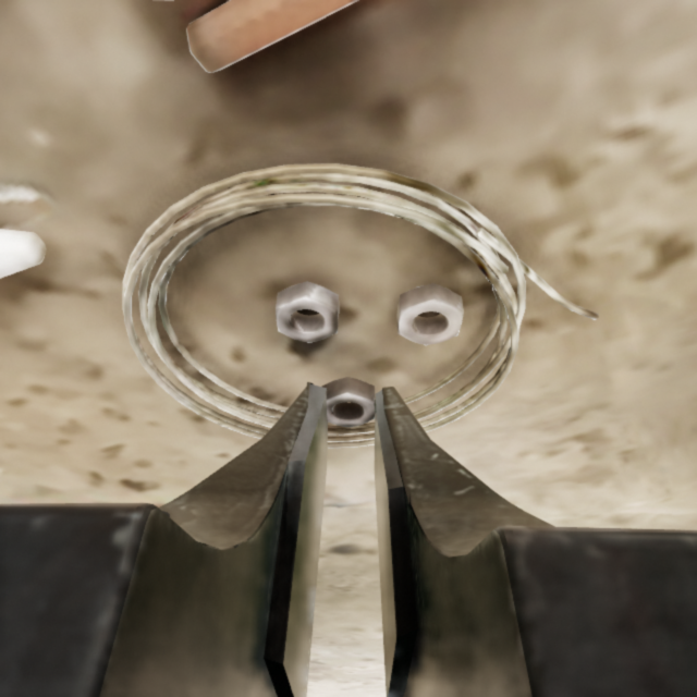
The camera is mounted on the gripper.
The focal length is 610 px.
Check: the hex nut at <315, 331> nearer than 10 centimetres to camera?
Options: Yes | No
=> No
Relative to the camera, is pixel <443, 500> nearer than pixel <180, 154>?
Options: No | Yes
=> Yes
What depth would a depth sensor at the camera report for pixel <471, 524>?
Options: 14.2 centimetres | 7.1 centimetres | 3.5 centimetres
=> 7.1 centimetres
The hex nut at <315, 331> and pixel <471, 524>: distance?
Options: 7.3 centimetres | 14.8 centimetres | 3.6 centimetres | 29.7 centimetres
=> 7.3 centimetres
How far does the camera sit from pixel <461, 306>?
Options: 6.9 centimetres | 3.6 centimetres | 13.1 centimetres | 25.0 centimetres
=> 13.1 centimetres
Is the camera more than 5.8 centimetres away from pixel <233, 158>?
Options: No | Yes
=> Yes
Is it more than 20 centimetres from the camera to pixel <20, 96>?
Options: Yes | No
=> No
